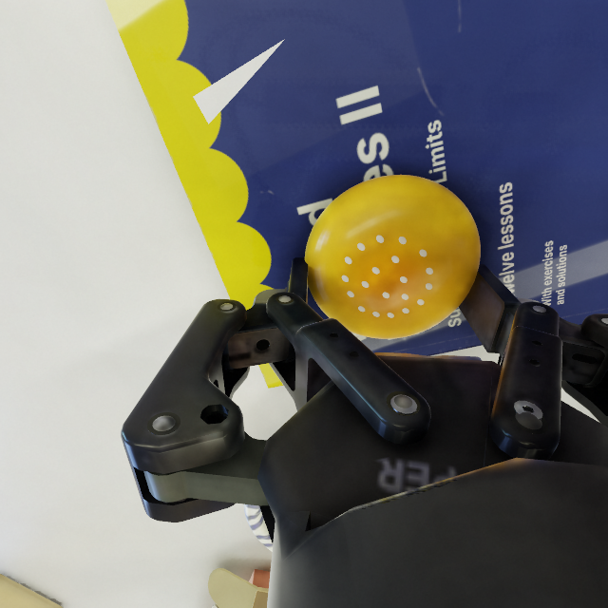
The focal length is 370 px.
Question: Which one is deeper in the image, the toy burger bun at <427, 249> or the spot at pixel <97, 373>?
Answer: the spot at pixel <97, 373>

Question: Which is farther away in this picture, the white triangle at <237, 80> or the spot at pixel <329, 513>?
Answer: the white triangle at <237, 80>

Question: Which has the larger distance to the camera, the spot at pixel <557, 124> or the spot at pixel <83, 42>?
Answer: the spot at pixel <83, 42>

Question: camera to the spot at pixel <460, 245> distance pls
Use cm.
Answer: around 13.9 cm

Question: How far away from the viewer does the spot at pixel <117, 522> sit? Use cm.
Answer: around 33.2 cm

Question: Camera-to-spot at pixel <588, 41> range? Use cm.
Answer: around 12.5 cm

